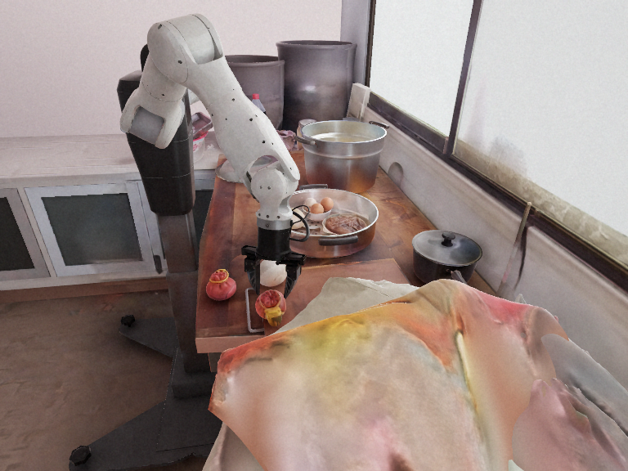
<question>Find which of the saucepan lid at (457, 244) and the steel soup pot at (331, 163) lies farther from the camera.</question>
<answer>the steel soup pot</answer>
<question>Estimate depth: the point at (128, 89). In metres, please.</question>
<answer>1.03 m</answer>
<question>Hey, which is nearer the camera, the point at (406, 307) or the point at (108, 173)?</question>
<answer>the point at (406, 307)</answer>
<question>In this picture, how far from the camera is the point at (75, 316)? In metres, please.</question>
<answer>2.12 m</answer>
<question>The point at (62, 275) — depth? In metres, please.</question>
<answer>2.17 m</answer>
<question>If you stretched a string from the saucepan lid at (457, 244) straight to the steel soup pot at (331, 163), how long would it be? In metres, please.</question>
<answer>0.64 m</answer>
<question>Is the point at (245, 91) out past 1 m from the camera?</question>
<answer>yes</answer>
